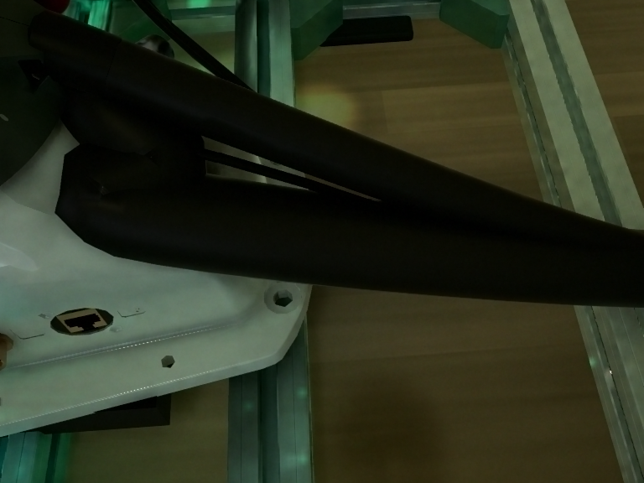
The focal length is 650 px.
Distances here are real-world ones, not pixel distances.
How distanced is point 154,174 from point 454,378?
0.640 feet

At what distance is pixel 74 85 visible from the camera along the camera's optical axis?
215 millimetres

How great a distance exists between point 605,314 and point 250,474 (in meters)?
0.18

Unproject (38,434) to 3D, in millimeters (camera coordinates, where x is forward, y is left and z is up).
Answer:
(294, 128, -87)

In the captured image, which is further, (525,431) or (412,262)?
(525,431)

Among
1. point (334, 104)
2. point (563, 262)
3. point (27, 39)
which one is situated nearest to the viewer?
point (27, 39)

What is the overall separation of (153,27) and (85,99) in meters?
0.26

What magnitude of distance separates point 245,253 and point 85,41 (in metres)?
0.09

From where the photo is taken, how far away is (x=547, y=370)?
34.0 cm

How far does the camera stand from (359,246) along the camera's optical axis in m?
0.25

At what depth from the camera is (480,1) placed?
1.441 feet

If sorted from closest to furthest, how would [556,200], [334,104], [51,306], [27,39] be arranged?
[27,39] < [51,306] < [556,200] < [334,104]

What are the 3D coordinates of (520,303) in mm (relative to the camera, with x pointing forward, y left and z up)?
(360, -110, -35)

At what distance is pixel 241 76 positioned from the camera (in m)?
0.40

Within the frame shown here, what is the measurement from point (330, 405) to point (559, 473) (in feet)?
0.38

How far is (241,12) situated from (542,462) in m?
0.33

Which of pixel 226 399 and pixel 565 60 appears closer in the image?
pixel 226 399

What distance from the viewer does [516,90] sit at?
430 millimetres

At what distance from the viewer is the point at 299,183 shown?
24.8 centimetres

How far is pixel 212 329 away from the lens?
0.29m

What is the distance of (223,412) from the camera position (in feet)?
1.09

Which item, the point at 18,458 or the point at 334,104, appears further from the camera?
the point at 334,104

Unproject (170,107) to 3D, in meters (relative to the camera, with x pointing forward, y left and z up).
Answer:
(0.220, 0.051, 0.045)
